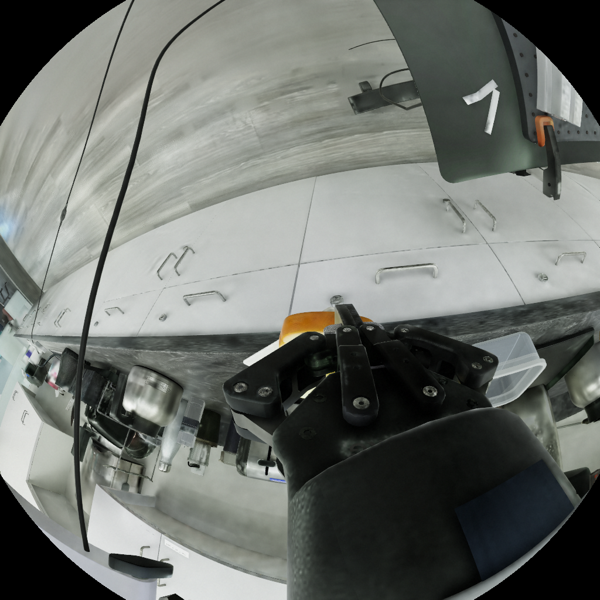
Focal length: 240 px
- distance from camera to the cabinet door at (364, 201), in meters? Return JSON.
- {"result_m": 0.598}
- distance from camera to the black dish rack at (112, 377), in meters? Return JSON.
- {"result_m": 0.587}
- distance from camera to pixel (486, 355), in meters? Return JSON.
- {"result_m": 0.087}
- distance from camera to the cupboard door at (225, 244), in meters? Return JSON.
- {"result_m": 0.648}
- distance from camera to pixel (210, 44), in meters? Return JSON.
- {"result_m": 0.497}
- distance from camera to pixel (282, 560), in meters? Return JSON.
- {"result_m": 0.444}
